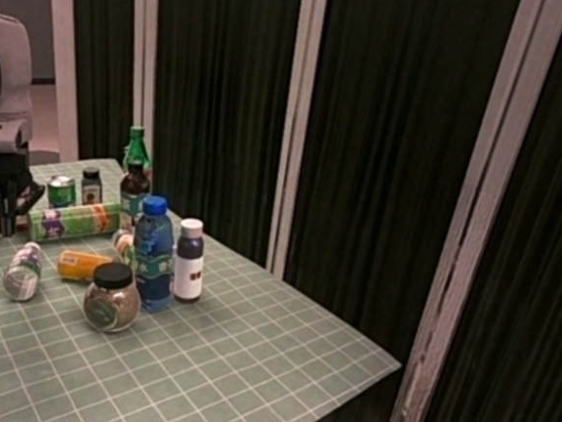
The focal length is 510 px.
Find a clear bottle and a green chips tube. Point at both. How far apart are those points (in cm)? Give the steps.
Clear bottle: at (27, 260), depth: about 90.4 cm
Green chips tube: at (78, 218), depth: about 109.6 cm
Difference in the image plane: about 9.2 cm
Depth difference = 109.6 - 90.4 = 19.2 cm
Straight-line distance = sqrt(difference in the image plane^2 + depth difference^2) = sqrt(9.2^2 + 19.2^2) = 21.3 cm
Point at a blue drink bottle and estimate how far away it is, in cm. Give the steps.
Position in the image: (158, 242)
Edge pixels: (133, 261), (172, 261)
Span in the image = 172 - 133 = 39 px
Physical span: about 6.6 cm
Distance from the camera = focal length * physical span / span in the image = 510 * 6.6 / 39 = 86.3 cm
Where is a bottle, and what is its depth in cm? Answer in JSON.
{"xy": [186, 277], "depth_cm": 90.9}
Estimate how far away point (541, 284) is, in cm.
85.9
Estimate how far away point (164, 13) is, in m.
1.49
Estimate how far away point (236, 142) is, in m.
1.46
